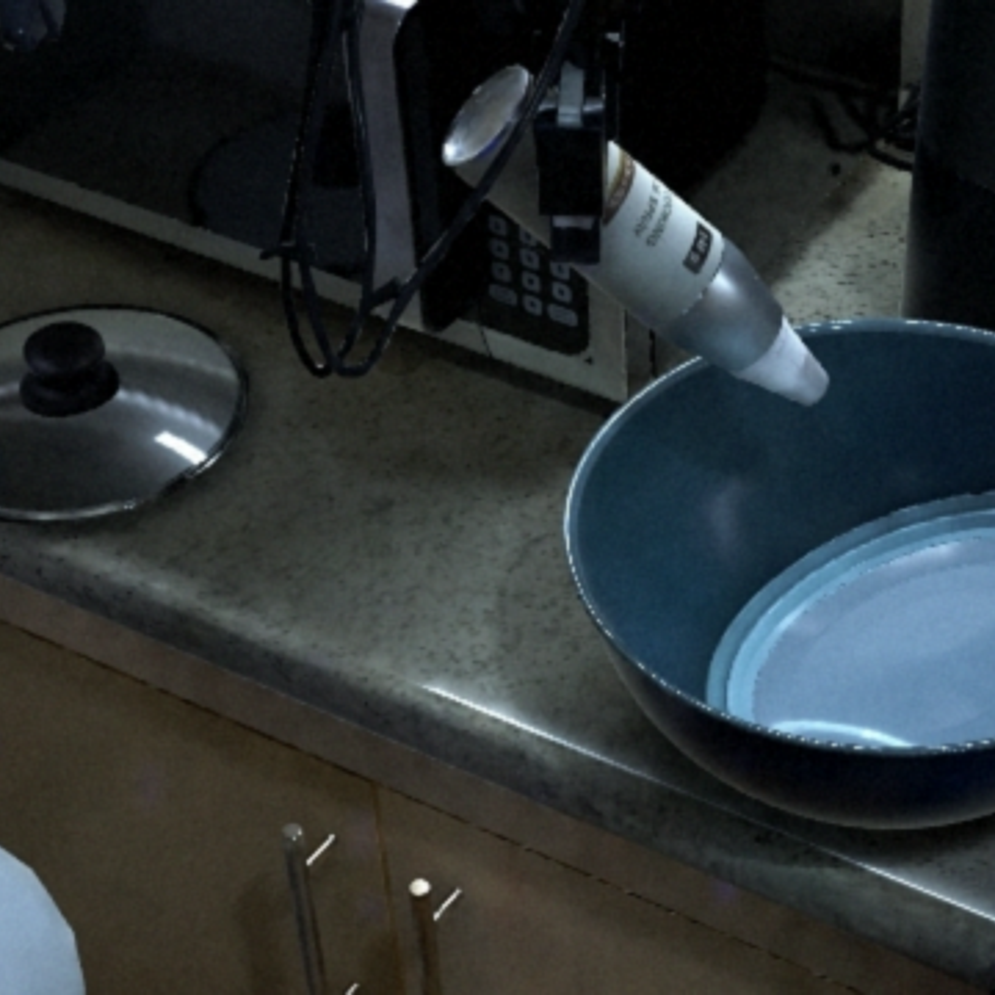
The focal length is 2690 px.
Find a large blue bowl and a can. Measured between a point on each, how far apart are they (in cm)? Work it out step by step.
Large blue bowl: at (706, 454), depth ≈ 133.2 cm
Can: at (661, 269), depth ≈ 115.6 cm
Difference in the image plane ≈ 7.9 cm
Depth difference = 133.2 − 115.6 = 17.6 cm
Distance = √(difference in the image plane² + depth difference²) = √(7.9² + 17.6²) = 19.3 cm
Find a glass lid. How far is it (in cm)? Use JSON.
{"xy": [70, 451], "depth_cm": 143.5}
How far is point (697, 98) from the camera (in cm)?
140.5
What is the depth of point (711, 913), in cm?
134.1
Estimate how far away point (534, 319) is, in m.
1.439
